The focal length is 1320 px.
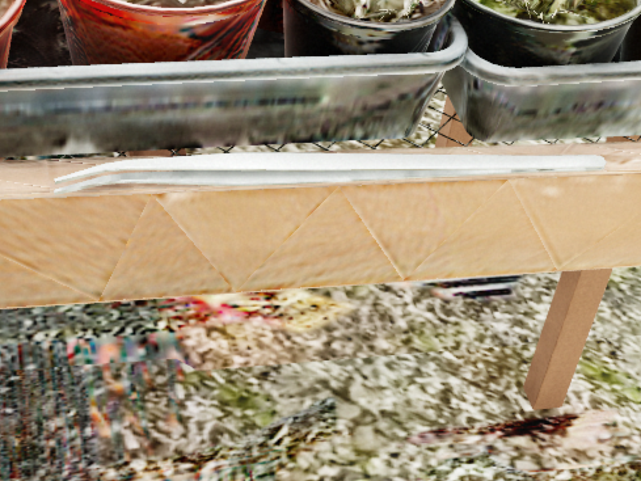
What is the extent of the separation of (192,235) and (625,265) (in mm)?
220

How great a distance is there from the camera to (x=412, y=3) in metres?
0.555

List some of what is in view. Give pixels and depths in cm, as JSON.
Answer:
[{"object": "tray", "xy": [536, 112], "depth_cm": 59.4}, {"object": "long thin strip", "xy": [346, 165], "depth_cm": 56.2}]

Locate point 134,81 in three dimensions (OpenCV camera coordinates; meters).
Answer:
(-0.072, -0.062, 0.525)

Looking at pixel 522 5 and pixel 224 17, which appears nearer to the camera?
pixel 224 17

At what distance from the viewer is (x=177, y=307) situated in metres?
1.502

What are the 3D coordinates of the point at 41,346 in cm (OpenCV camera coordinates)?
(-29.3, 11.2, 143.2)

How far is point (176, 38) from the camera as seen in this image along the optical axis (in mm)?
534

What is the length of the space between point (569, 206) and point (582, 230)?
19 mm

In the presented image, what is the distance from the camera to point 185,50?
54.1cm

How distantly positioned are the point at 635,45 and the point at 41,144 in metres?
0.278

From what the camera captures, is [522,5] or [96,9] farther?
[522,5]

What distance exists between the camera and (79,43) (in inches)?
21.90

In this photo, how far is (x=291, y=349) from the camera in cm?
147.5

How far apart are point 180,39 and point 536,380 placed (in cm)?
97.8

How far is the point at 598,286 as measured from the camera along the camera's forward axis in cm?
133.7

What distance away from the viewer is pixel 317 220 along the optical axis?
580 mm
